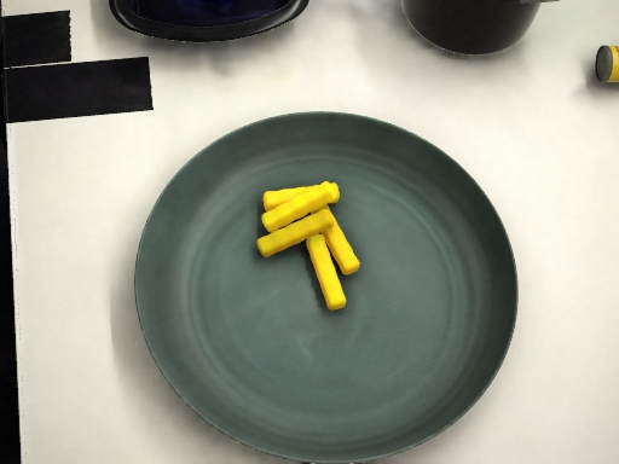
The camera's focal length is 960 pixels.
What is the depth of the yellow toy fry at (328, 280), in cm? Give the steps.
Actual size ≈ 5.4 cm
Edge pixels: (313, 235), (338, 308)
Apparent size = √((338 − 313)² + (308 − 235)²) = 77 px
Distance from the camera = focal length × actual size ÷ apparent size = 960 × 5.4 ÷ 77 = 67.3 cm
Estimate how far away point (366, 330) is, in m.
0.65
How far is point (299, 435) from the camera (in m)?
0.61
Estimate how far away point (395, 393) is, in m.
0.63
